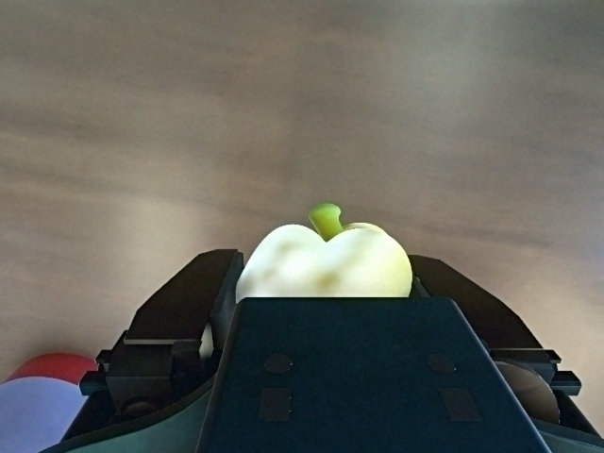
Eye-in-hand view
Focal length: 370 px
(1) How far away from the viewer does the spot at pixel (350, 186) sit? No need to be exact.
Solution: 15 centimetres
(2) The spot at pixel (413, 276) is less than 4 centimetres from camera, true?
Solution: no
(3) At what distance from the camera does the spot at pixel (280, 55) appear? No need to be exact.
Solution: 14 centimetres
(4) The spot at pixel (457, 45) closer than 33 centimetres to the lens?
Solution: yes
